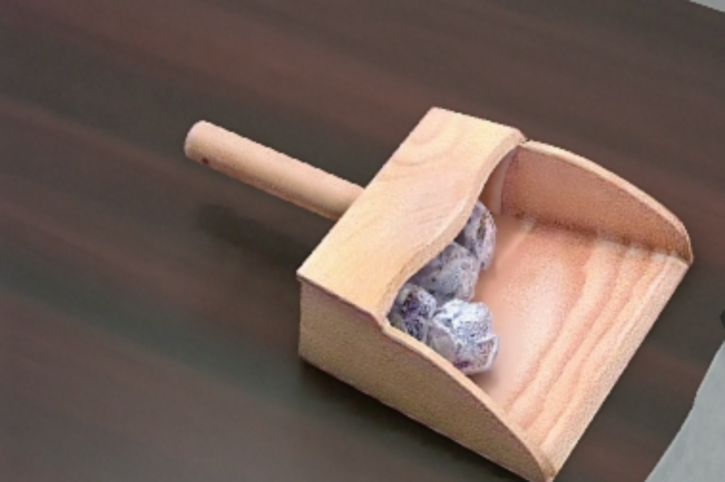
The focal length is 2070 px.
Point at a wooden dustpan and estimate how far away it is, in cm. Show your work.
Pixel: (615, 284)
Endpoints: (193, 124), (631, 359)
Size in pixels = √((631 - 193)² + (359 - 124)²) = 497 px
Real size ≈ 28.4 cm
Distance from the camera = focal length · real size / size in pixels = 2070 · 28.4 / 497 = 118.3 cm
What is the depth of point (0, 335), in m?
1.133
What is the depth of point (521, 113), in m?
1.307
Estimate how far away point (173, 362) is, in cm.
113.0
